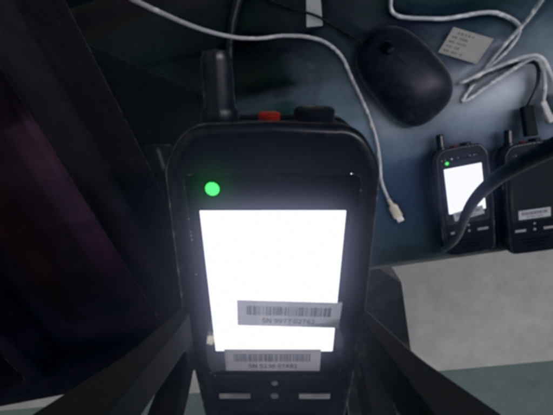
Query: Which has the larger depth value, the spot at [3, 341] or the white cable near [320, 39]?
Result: white cable near [320, 39]
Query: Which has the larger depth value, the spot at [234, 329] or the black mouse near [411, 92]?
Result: black mouse near [411, 92]
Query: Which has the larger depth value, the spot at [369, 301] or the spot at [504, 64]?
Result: spot at [369, 301]
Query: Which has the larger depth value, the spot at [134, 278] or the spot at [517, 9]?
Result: spot at [517, 9]
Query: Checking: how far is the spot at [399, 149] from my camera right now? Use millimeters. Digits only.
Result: 374
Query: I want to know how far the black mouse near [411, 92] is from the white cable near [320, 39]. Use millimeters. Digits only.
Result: 119
